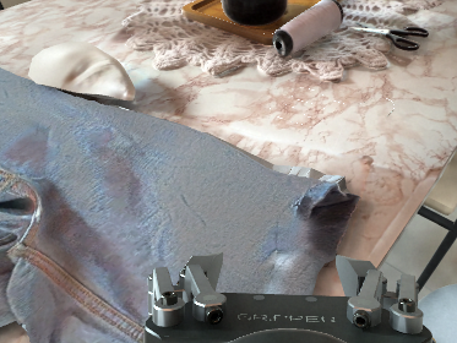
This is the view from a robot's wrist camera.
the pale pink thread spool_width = 4.5 cm.
